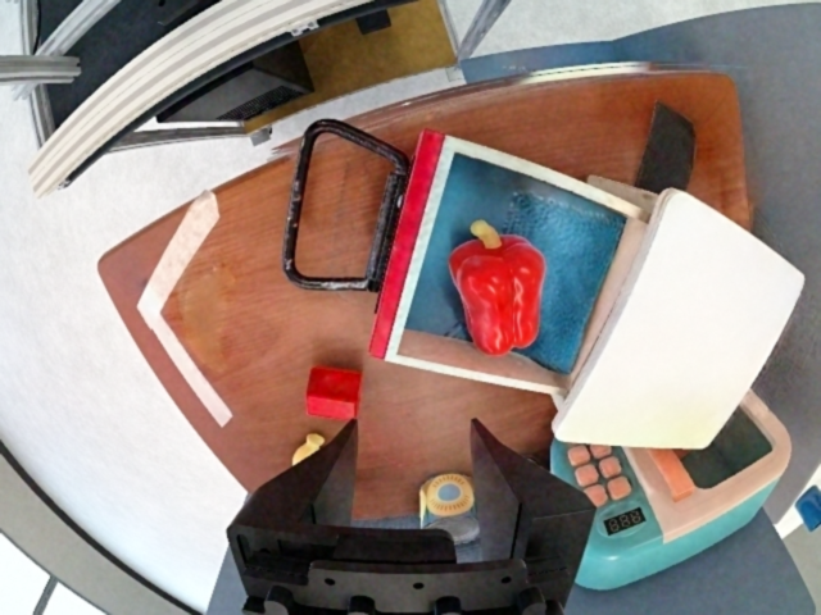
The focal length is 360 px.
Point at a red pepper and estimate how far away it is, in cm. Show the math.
Location: (508, 286)
Edges: (460, 296), (545, 270)
Span in the image = sqrt((545 - 460)^2 + (296 - 270)^2) = 89 px
True span ≈ 4.3 cm
Distance = focal length * true span / span in the image = 360 * 4.3 / 89 = 17.4 cm
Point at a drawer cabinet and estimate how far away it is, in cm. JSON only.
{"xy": [722, 319], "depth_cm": 14.9}
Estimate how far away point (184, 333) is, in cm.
27.5
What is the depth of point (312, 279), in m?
0.20
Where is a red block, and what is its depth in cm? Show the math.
Location: (329, 396)
Edges: (306, 389), (360, 396)
Span in the image = sqrt((360 - 306)^2 + (396 - 389)^2) = 54 px
True span ≈ 4.0 cm
Distance = focal length * true span / span in the image = 360 * 4.0 / 54 = 26.7 cm
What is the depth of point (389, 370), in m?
0.29
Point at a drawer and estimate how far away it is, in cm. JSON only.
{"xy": [409, 218], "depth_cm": 14.8}
